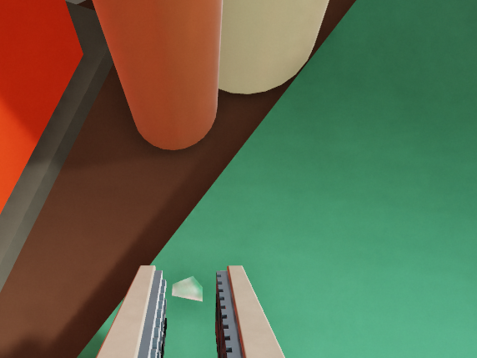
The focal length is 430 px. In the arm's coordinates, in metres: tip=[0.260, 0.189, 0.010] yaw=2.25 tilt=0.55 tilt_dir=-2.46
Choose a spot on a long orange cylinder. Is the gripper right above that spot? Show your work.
Long orange cylinder: pixel (153, 42)
Where the gripper would land: (191, 309)
Offset right in the picture ~ -0.010 m
Offset up in the picture ~ 0.071 m
Picture right, in the arm's axes = (cos(yaw), sin(yaw)) = (cos(2.25), sin(2.25)) = (-0.628, 0.778)
Picture up, in the arm's axes = (-sin(yaw), cos(yaw)) = (-0.778, -0.628)
Move = offset right * picture right + offset up * picture up = -0.010 * (-0.628, 0.778) + 0.071 * (-0.778, -0.628) = (-0.049, -0.052) m
Target = tip + move = (0.260, 0.189) + (-0.049, -0.052) = (0.211, 0.137) m
Distance to move = sqrt((-0.049)**2 + (-0.052)**2) = 0.071 m
Lined up (within 0.02 m)? 0.071 >= 0.02, so no
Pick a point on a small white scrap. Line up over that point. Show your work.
Small white scrap: pixel (184, 291)
Where the gripper would land: (191, 309)
Offset right in the picture ~ -0.002 m
Offset up in the picture ~ 0.005 m
Picture right, in the arm's axes = (cos(yaw), sin(yaw)) = (cos(2.25), sin(2.25)) = (-0.628, 0.778)
Picture up, in the arm's axes = (-sin(yaw), cos(yaw)) = (-0.778, -0.628)
Move = offset right * picture right + offset up * picture up = -0.002 * (-0.628, 0.778) + 0.005 * (-0.778, -0.628) = (-0.003, -0.005) m
Target = tip + move = (0.260, 0.189) + (-0.003, -0.005) = (0.257, 0.184) m
Distance to move = sqrt((-0.003)**2 + (-0.005)**2) = 0.006 m
Lined up before moving (within 0.02 m)? 0.006 < 0.02, so yes
